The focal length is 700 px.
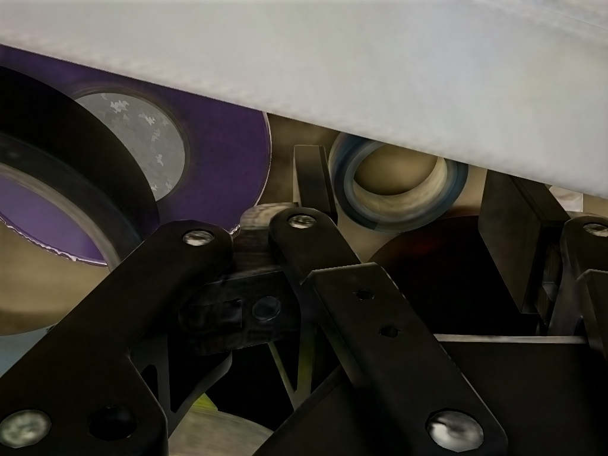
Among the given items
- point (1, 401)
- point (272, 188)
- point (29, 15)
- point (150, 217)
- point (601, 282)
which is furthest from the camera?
point (272, 188)

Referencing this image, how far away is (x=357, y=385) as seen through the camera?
0.286 ft

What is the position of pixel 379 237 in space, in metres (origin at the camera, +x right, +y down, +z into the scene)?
(0.023, 0.003, 0.216)

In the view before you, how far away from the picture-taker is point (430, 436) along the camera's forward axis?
7.5 centimetres

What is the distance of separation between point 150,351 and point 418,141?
0.051m

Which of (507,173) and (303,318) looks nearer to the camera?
(507,173)

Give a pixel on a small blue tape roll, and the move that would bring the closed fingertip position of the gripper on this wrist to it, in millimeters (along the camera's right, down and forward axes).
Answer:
(344,154), offset (-14, -8, 9)

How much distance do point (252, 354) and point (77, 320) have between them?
0.331 feet

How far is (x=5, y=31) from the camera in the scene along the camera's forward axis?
0.062 metres

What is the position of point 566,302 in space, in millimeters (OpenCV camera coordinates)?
(44, 12, 118)

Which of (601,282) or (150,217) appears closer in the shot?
(601,282)

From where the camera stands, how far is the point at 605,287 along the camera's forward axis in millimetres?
104

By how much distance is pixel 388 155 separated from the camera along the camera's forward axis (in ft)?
0.647

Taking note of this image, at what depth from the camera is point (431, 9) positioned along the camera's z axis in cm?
6.4

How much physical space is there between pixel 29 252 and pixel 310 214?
0.117 meters

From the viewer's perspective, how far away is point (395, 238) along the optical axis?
0.211 meters

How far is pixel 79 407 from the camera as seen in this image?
3.24 inches
